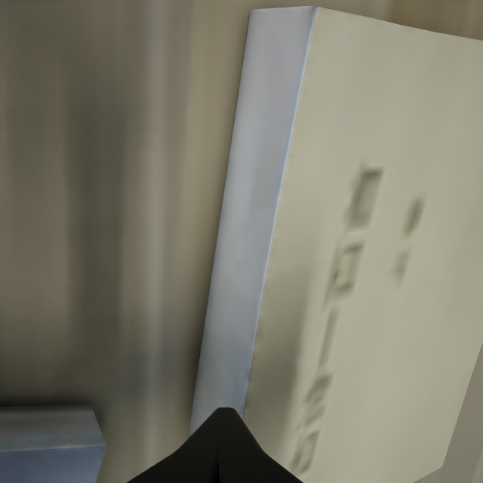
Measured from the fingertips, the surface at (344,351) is seventy-one millimetres away.
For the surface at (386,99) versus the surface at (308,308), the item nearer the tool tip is the surface at (308,308).
